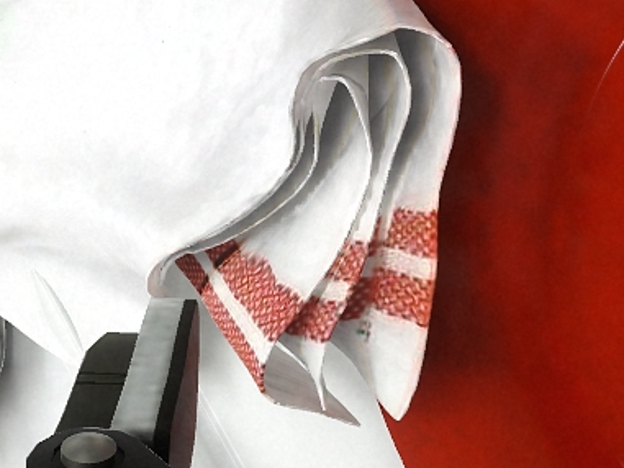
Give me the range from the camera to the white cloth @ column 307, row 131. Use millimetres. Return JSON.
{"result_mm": 255}

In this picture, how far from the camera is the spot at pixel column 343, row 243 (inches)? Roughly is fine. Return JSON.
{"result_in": 10}

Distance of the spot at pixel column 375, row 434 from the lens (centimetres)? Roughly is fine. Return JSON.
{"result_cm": 33}

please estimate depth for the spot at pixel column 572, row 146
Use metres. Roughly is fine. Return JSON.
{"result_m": 0.26}

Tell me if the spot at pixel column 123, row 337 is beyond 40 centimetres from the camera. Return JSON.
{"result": false}

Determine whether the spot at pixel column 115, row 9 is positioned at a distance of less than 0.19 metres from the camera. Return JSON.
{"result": false}

